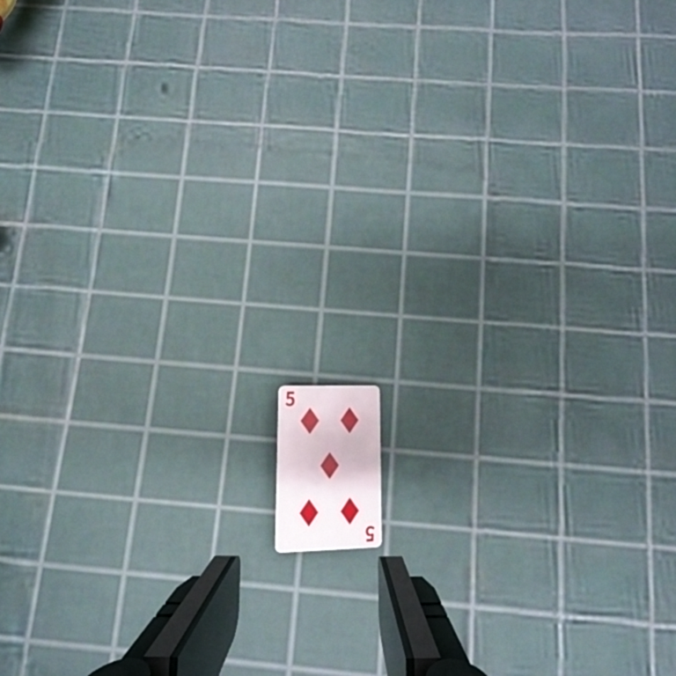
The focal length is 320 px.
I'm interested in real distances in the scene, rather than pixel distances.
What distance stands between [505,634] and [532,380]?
135 mm

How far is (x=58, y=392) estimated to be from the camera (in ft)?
0.613

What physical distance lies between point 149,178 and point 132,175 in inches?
0.43

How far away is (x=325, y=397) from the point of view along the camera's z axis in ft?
0.585

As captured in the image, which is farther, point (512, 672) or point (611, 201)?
point (611, 201)

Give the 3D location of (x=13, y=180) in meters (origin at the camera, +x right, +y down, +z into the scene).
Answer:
(-0.205, -0.100, 0.202)

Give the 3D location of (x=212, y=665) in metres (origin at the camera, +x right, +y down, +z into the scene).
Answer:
(-0.030, 0.078, 0.076)

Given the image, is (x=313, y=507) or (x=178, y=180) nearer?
(x=313, y=507)

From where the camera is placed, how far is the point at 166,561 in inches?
6.91

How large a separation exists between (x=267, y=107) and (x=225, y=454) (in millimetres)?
216

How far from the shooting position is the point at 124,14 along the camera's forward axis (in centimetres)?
21.5

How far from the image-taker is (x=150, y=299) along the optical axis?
192mm

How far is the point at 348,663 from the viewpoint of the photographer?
0.168m

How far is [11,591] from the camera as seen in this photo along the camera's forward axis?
175 millimetres

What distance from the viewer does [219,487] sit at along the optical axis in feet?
0.589

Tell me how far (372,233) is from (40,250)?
0.673ft
